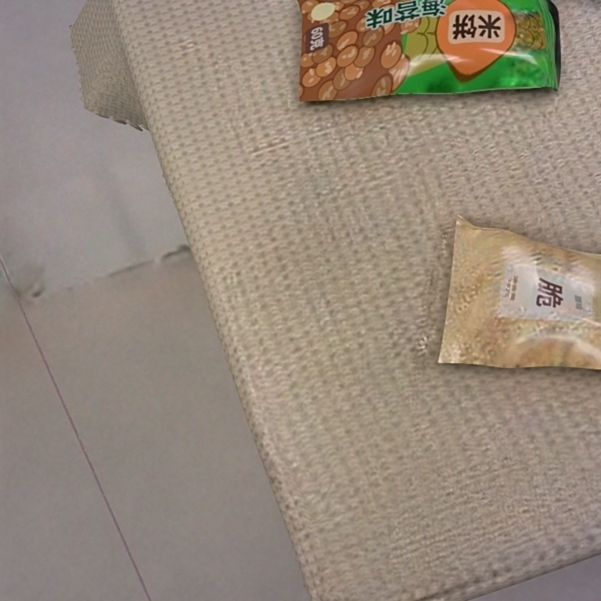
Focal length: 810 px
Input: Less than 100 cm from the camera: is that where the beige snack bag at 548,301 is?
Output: Yes.
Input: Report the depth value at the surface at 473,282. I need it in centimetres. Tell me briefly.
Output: Looks like 58.6 cm.
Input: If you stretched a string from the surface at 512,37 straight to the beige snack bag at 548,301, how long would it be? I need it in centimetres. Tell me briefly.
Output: Around 21.8 cm, point to point.
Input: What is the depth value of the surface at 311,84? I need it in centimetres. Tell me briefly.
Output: 65.4 cm, roughly.
